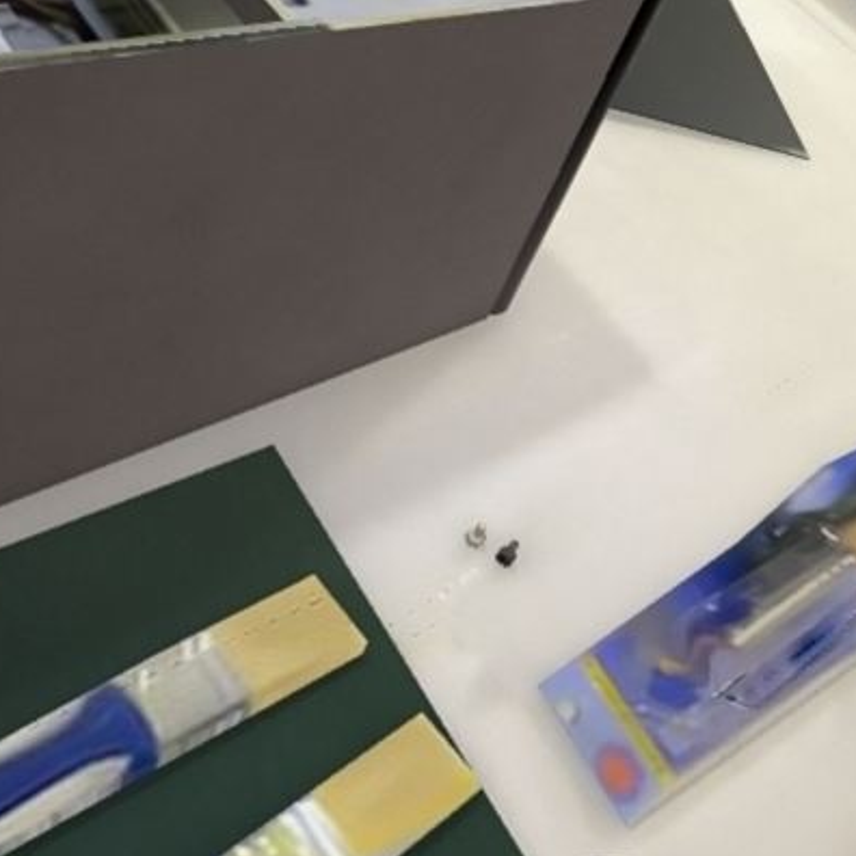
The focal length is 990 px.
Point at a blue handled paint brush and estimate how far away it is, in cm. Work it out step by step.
Position in the image: (139, 712)
Endpoints: (13, 734), (62, 821)
Size in the image = sqrt((62 - 13)^2 + (821 - 734)^2) = 100 px
Physical size: about 2.7 cm
Distance from the camera = focal length * physical size / size in the image = 990 * 2.7 / 100 = 26.7 cm
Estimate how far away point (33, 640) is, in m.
0.298
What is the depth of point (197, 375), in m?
0.339
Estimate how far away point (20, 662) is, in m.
0.292
